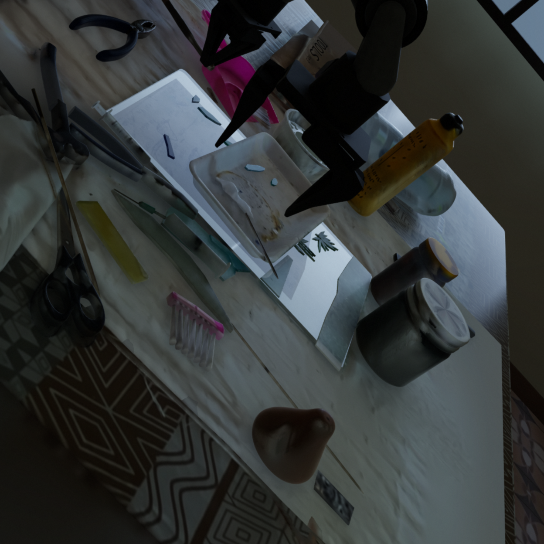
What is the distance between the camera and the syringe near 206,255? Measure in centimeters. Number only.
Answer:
89.8
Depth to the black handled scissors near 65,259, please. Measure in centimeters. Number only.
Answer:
73.4
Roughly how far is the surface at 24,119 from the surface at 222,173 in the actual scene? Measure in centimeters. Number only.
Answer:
30.6
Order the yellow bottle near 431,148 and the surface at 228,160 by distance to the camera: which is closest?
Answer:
surface at 228,160
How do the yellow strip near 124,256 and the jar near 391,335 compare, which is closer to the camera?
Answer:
yellow strip
